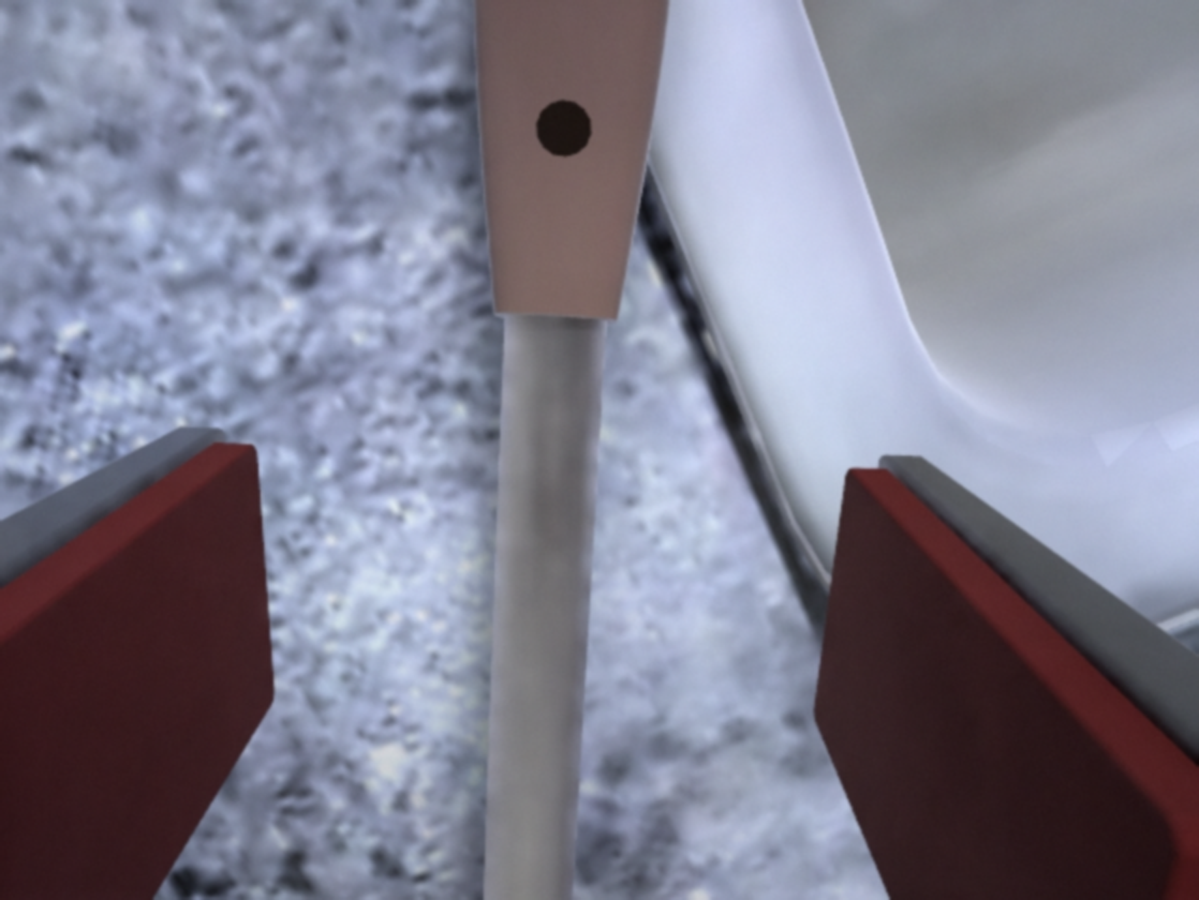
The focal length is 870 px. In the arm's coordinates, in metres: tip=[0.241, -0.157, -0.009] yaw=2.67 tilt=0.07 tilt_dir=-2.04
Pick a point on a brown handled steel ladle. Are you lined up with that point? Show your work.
Brown handled steel ladle: pixel (538, 74)
Going straight down, the gripper lands at: (563, 462)
Gap right in the image ~ -0.005 m
Gap up in the image ~ 0.049 m
Image right, in the arm's axes = (cos(yaw), sin(yaw)) = (cos(2.67), sin(2.67)) = (-0.891, 0.454)
Image up, in the arm's axes = (-sin(yaw), cos(yaw)) = (-0.454, -0.891)
Move = gap right * image right + gap up * image up = -0.005 * (-0.891, 0.454) + 0.049 * (-0.454, -0.891) = (-0.018, -0.046) m
Goal = tip + move = (0.241, -0.157) + (-0.018, -0.046) = (0.223, -0.203) m
Distance to move = sqrt((-0.018)**2 + (-0.046)**2) = 0.049 m
Lined up (within 0.02 m)? 0.049 >= 0.02, so no
